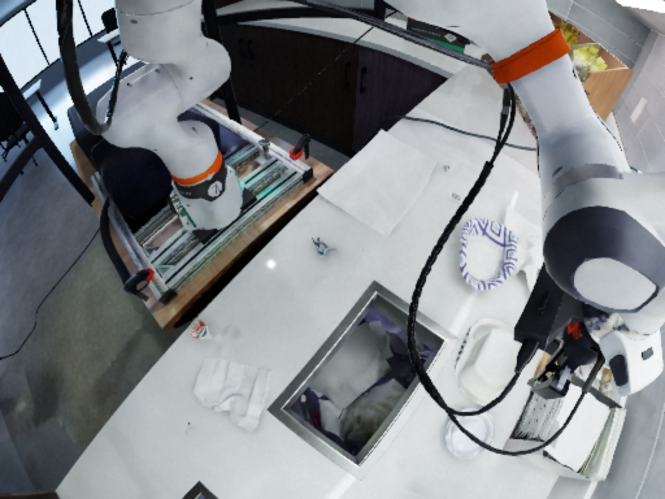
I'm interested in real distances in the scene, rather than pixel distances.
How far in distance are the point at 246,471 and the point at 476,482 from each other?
375 mm

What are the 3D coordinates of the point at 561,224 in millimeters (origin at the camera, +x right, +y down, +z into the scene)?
(148, -16, 143)

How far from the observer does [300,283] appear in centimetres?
50.4

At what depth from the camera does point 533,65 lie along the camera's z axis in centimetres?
14.7

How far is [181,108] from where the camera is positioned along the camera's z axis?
37.8 cm

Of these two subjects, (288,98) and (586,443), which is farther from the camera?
(288,98)

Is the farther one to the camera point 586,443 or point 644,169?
point 644,169

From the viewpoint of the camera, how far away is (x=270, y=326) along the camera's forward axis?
18.28 inches

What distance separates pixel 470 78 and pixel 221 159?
40.92 inches

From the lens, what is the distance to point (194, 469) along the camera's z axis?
13.11 inches

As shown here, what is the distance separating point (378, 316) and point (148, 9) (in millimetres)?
768

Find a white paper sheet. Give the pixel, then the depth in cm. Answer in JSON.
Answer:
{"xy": [377, 172], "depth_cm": 63.6}

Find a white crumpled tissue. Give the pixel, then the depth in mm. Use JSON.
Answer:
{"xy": [248, 400], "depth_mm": 392}

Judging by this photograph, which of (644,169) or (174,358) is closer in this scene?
(174,358)

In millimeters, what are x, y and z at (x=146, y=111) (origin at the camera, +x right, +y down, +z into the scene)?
(-271, -201, 322)

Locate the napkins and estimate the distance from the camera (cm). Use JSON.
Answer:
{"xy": [611, 417], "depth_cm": 25.3}

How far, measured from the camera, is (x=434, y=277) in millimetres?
511

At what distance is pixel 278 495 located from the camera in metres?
0.323

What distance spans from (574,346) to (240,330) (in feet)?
1.585

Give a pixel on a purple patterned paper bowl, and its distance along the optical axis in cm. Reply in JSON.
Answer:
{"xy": [478, 261], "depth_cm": 52.5}

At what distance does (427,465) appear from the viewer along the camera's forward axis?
346mm

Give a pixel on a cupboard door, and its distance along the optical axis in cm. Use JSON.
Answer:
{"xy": [282, 76], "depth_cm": 162.4}
